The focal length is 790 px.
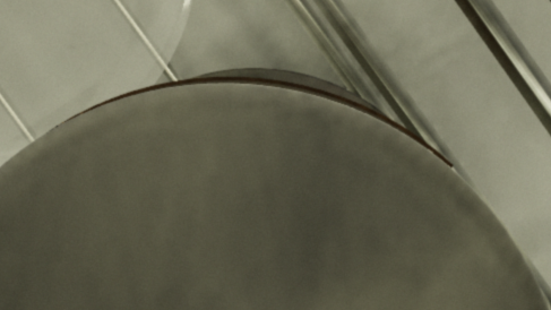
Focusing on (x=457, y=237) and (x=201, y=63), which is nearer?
(x=457, y=237)

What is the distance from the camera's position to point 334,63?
15.1 cm

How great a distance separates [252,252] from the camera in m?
0.073

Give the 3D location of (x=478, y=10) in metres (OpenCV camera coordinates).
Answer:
(0.025, -0.018, 0.098)

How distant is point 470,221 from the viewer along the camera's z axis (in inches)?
2.86

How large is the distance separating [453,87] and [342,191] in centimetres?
11.3

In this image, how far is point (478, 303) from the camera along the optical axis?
0.239 ft

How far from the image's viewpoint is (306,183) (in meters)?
0.073

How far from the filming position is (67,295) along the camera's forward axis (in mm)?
73

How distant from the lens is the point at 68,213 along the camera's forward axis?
0.239 ft

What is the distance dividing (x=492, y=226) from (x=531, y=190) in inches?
4.43

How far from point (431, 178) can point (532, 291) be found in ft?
0.046

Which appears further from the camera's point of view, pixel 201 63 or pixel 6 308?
pixel 201 63

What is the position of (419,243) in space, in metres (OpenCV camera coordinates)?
(0.013, 0.008, 0.073)

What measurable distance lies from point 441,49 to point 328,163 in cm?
11.3

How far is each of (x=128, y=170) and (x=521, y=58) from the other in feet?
0.172

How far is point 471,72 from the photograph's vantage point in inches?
7.02

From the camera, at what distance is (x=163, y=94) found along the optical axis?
0.073 m

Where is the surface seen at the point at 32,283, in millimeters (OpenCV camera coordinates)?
(-23, 12, 73)
